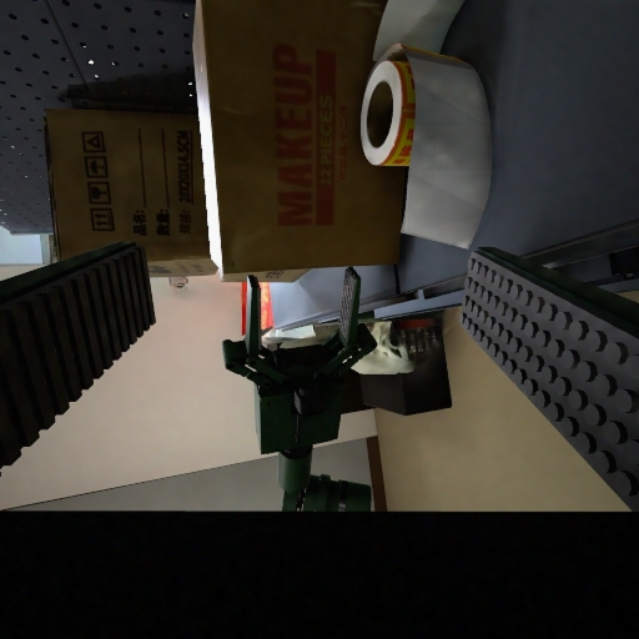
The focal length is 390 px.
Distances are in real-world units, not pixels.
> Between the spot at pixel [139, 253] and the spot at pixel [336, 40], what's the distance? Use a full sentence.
distance from the spot at pixel [139, 253] to the spot at pixel [336, 40] is roughly 28.9 centimetres
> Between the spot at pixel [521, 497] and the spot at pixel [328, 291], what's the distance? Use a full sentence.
distance from the spot at pixel [521, 497] to the spot at pixel [328, 291] is roughly 160.4 centimetres
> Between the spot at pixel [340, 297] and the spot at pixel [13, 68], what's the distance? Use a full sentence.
distance from the spot at pixel [340, 297] to the spot at pixel [13, 68] is roughly 44.7 centimetres
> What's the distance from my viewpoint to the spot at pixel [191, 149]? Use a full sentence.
The camera is separated from the spot at pixel [191, 149] by 49.4 centimetres.
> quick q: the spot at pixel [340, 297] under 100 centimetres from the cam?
Yes
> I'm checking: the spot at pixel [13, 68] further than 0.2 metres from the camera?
Yes
